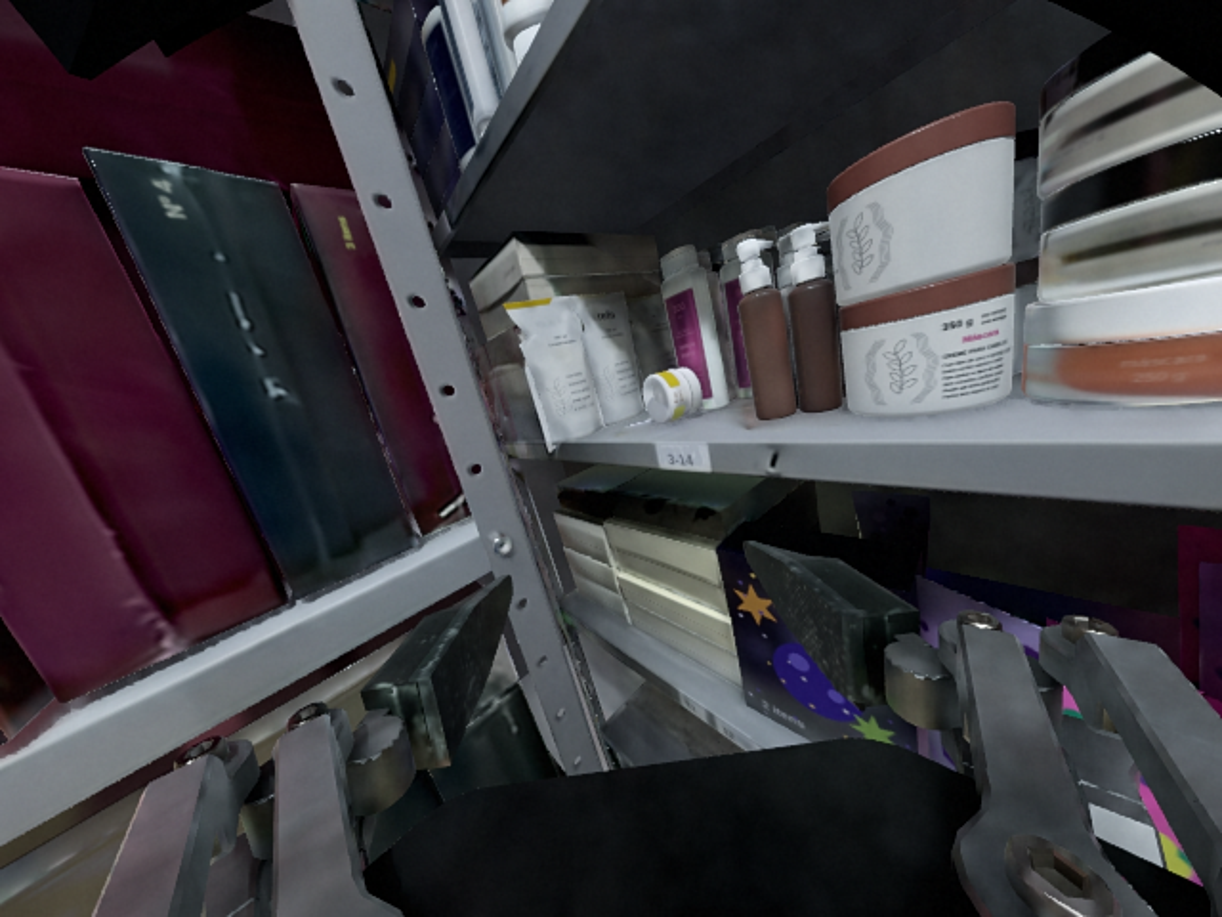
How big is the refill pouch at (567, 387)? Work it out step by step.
Real size ≈ 18.9 cm
Opposite edges: (538, 300), (584, 435)
Apparent size = sqrt((584 - 538)^2 + (435 - 300)^2) = 143 px
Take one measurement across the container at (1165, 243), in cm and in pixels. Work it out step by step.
Real size ≈ 3.9 cm
Opposite edges: (1123, 206), (1139, 290)
Apparent size = sqrt((1139 - 1123)^2 + (290 - 206)^2) = 86 px
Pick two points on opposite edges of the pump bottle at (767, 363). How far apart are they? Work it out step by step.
Real size ≈ 11.4 cm
Opposite edges: (757, 288), (776, 419)
Apparent size = sqrt((776 - 757)^2 + (419 - 288)^2) = 132 px
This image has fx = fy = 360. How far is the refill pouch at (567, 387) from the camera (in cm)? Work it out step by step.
Depth = focal length * real size / apparent size = 360 * 18.9 / 143 = 47.6 cm
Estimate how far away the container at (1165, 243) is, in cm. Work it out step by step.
Depth = focal length * real size / apparent size = 360 * 3.9 / 86 = 16.3 cm
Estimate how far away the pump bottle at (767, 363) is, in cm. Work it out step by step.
Depth = focal length * real size / apparent size = 360 * 11.4 / 132 = 31.1 cm
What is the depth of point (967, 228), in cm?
20.4
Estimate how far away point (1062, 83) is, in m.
0.176
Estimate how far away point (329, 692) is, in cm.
21.4
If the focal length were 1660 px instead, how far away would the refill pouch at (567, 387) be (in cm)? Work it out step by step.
Depth = focal length * real size / apparent size = 1660 * 18.9 / 143 = 219.4 cm
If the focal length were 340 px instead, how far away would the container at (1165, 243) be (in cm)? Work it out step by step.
Depth = focal length * real size / apparent size = 340 * 3.9 / 86 = 15.4 cm
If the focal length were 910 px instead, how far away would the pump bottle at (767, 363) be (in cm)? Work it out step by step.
Depth = focal length * real size / apparent size = 910 * 11.4 / 132 = 78.6 cm
